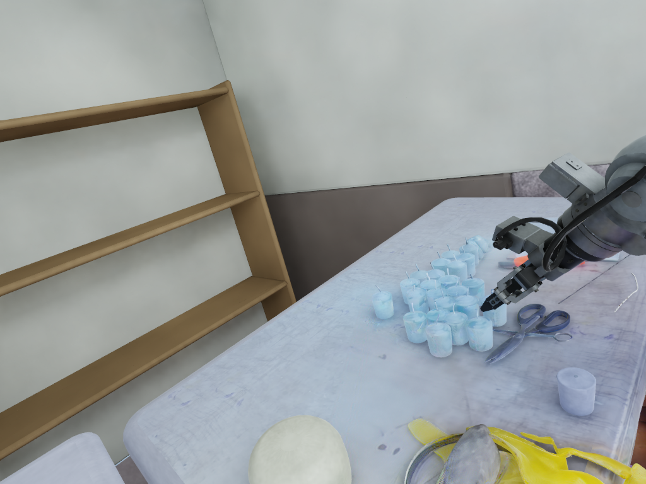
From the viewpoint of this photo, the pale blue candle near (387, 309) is seventy-four centimetres away.
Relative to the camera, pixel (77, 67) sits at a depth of one hundred fifty-five centimetres.
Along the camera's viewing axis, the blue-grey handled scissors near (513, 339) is sixty centimetres out.
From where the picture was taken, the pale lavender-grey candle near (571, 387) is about forty-five centimetres away.
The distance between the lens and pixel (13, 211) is one hundred forty-three centimetres.
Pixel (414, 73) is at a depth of one hundred thirty-three centimetres.
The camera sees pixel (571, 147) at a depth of one hundred eleven centimetres.
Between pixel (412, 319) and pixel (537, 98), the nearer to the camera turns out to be pixel (412, 319).
